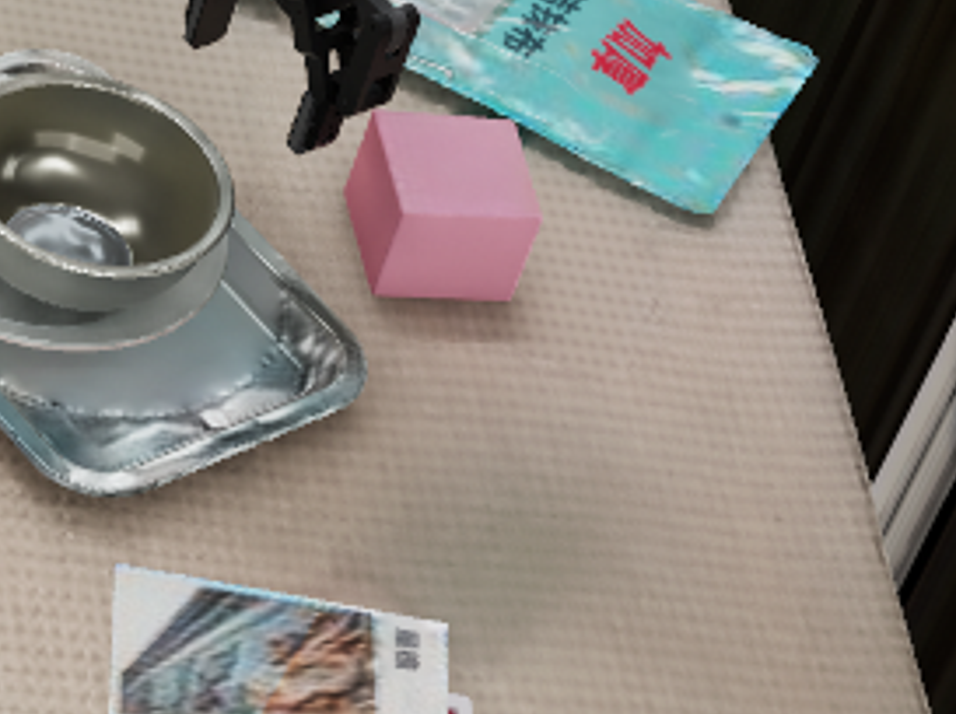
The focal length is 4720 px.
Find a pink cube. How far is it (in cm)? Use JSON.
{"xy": [421, 236], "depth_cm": 221.8}
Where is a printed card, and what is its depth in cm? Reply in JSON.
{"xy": [348, 659], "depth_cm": 205.6}
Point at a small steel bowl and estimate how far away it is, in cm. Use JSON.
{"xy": [68, 187], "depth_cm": 223.7}
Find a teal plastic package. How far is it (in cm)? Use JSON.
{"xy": [579, 78], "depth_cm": 236.3}
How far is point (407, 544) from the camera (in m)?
2.122
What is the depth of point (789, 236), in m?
2.341
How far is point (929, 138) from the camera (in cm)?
267.0
